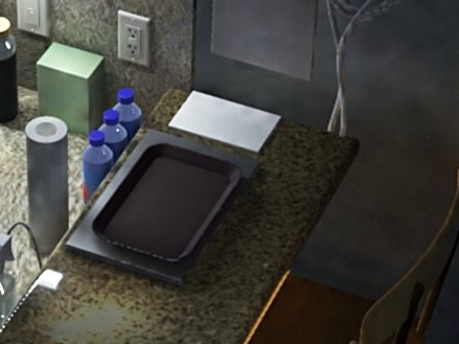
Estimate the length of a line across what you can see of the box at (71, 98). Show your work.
Real size ~ 16.9 cm
Opposite edges: (71, 47), (71, 130)
Apparent size = 130 - 47 = 83 px
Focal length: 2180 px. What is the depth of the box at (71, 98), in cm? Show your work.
Depth = focal length * real size / apparent size = 2180 * 16.9 / 83 = 443.9 cm
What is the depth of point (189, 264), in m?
3.945
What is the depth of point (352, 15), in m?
4.047
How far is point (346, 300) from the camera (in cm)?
437.0
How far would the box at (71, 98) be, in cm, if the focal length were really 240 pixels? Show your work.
Depth = focal length * real size / apparent size = 240 * 16.9 / 83 = 48.9 cm
